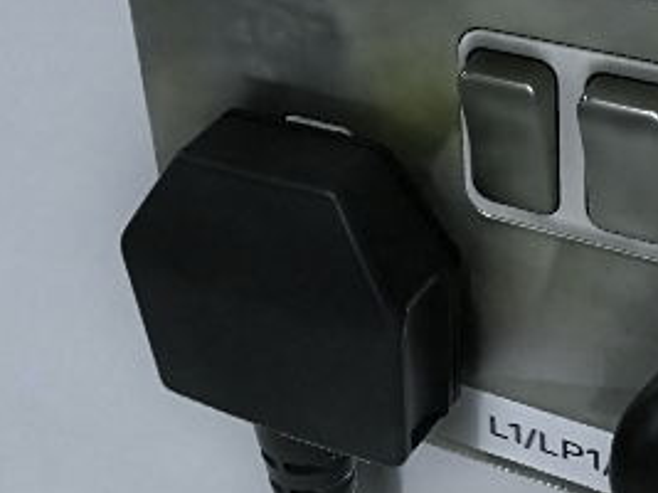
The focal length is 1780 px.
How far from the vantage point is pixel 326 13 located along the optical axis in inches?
9.71

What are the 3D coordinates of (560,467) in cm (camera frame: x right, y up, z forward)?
(3.5, -3.3, 26.9)

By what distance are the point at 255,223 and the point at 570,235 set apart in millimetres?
44

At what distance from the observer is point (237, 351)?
0.265m

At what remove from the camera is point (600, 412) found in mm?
259

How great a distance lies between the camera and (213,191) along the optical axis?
0.255 meters

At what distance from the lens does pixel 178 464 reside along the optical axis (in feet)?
1.080

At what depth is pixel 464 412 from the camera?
0.901 ft

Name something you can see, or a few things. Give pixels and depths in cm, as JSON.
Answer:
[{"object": "black plug", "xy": [247, 223], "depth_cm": 25.3}]

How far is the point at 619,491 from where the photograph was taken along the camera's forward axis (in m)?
0.226

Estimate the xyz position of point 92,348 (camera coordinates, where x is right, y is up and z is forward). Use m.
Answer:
(-0.044, -0.019, 0.325)

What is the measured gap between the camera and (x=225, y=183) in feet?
0.833
